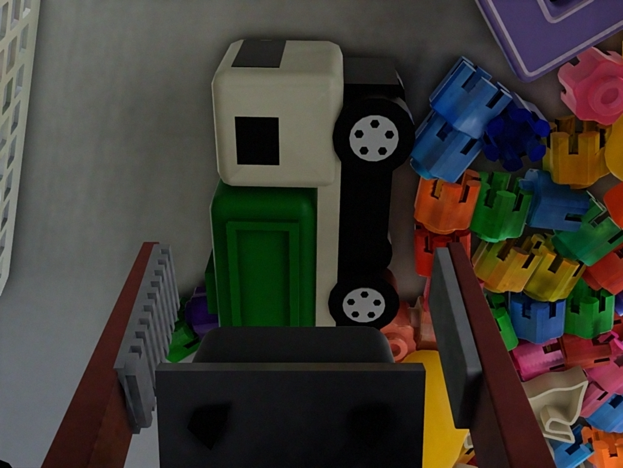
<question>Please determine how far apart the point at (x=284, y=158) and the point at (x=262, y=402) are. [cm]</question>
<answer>10.9</answer>
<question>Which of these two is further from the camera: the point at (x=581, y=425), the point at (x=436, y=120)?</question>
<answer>point at (x=581, y=425)</answer>
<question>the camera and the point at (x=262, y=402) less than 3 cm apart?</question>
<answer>Nope.</answer>
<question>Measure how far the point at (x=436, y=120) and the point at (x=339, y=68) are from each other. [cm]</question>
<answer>3.6</answer>
